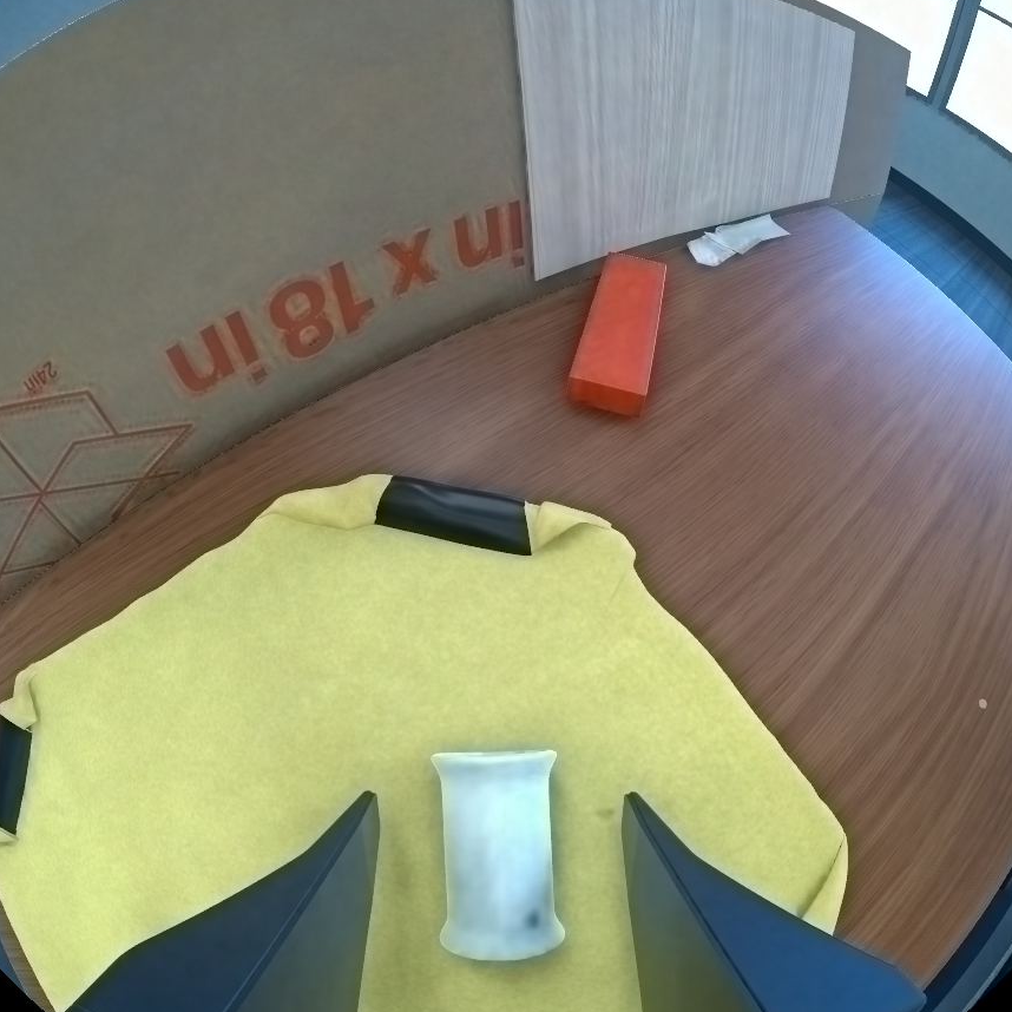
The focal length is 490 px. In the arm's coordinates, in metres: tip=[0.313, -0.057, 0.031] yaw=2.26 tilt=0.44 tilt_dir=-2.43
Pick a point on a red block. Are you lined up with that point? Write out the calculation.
Red block: at (619, 352)
Spot straight below the gripper: (501, 809)
Error right in the picture ≈ 0.043 m
Error up in the picture ≈ 0.148 m
Picture right, in the arm's axes = (cos(yaw), sin(yaw)) = (cos(2.26), sin(2.26)) = (-0.636, 0.772)
Picture up, in the arm's axes = (-sin(yaw), cos(yaw)) = (-0.772, -0.636)
Move = error right × picture right + error up × picture up = 0.043 × (-0.636, 0.772) + 0.148 × (-0.772, -0.636) = (-0.142, -0.061) m
New position = tip + move = (0.313, -0.057) + (-0.142, -0.061) = (0.171, -0.118) m
Distance to move = √((-0.142)² + (-0.061)²) = 0.155 m
Lined up (within 0.02 m)? 0.155 ≥ 0.02, so no
